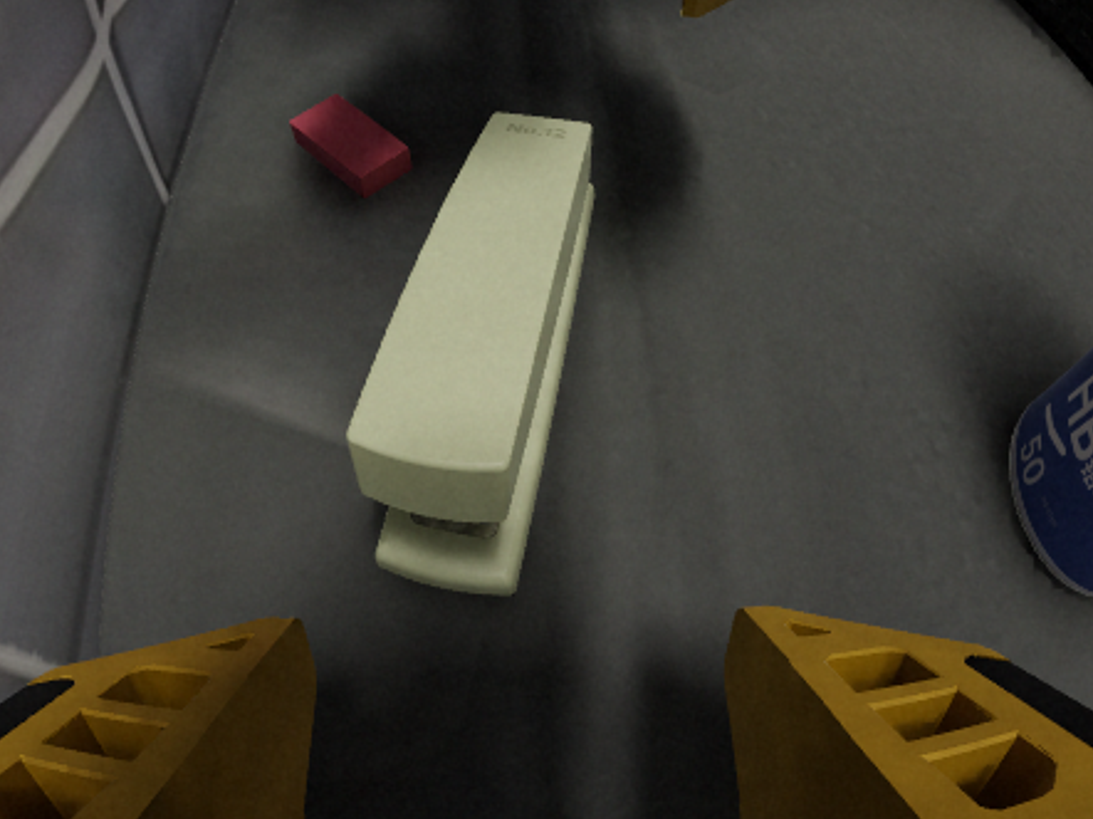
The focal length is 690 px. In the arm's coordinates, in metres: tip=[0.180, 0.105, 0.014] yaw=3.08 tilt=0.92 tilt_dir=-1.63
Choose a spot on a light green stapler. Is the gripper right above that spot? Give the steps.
Light green stapler: at (483, 290)
Going straight down, the gripper lands at: (520, 674)
Gap right in the image ≈ -0.005 m
Gap up in the image ≈ 0.063 m
Image right, in the arm's axes = (cos(yaw), sin(yaw)) = (cos(3.08), sin(3.08)) = (-0.998, 0.062)
Image up, in the arm's axes = (-sin(yaw), cos(yaw)) = (-0.062, -0.998)
Move = gap right × image right + gap up × image up = -0.005 × (-0.998, 0.062) + 0.063 × (-0.062, -0.998) = (0.001, -0.063) m
Target = tip + move = (0.180, 0.105) + (0.001, -0.063) = (0.181, 0.042) m
Distance to move = √(0.001² + (-0.063)²) = 0.063 m
Lined up (within 0.02 m)? 0.063 ≥ 0.02, so no
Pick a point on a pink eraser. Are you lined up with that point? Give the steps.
Pink eraser: at (349, 159)
Going straight down, the gripper lands at: (520, 674)
Gap right in the image ≈ -0.047 m
Gap up in the image ≈ 0.144 m
Image right, in the arm's axes = (cos(yaw), sin(yaw)) = (cos(3.08), sin(3.08)) = (-0.998, 0.062)
Image up, in the arm's axes = (-sin(yaw), cos(yaw)) = (-0.062, -0.998)
Move = gap right × image right + gap up × image up = -0.047 × (-0.998, 0.062) + 0.144 × (-0.062, -0.998) = (0.038, -0.147) m
Target = tip + move = (0.180, 0.105) + (0.038, -0.147) = (0.218, -0.042) m
Distance to move = √(0.038² + (-0.147)²) = 0.152 m
Lined up (within 0.02 m)? 0.152 ≥ 0.02, so no
